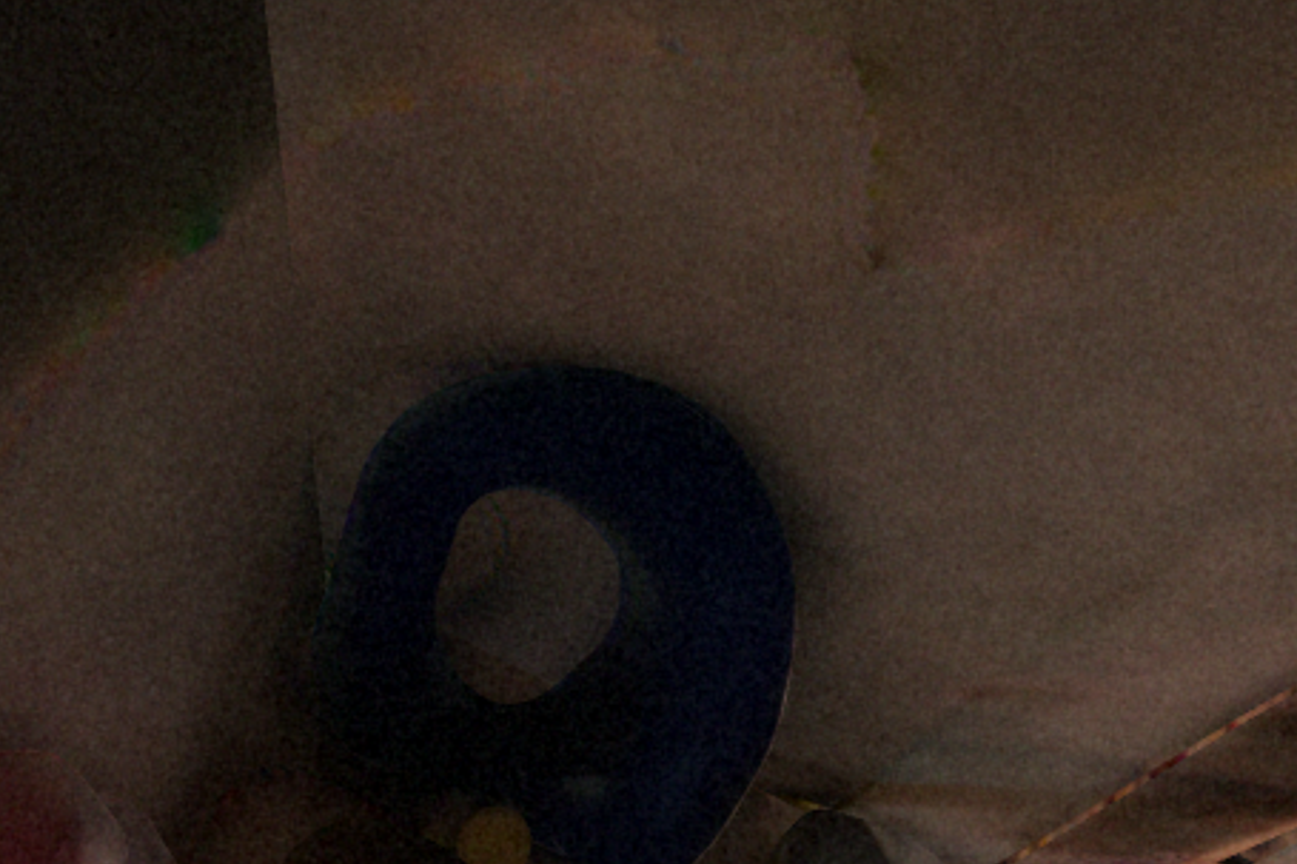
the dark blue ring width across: 15.3 cm
